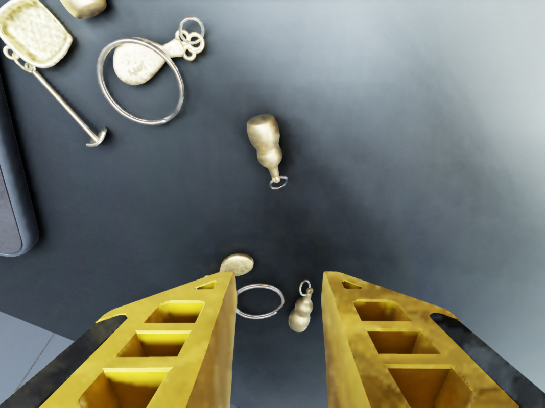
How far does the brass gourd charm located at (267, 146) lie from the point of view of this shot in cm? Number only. 10.6
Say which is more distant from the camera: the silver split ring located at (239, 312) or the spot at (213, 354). silver split ring located at (239, 312)
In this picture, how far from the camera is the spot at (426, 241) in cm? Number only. 14.5
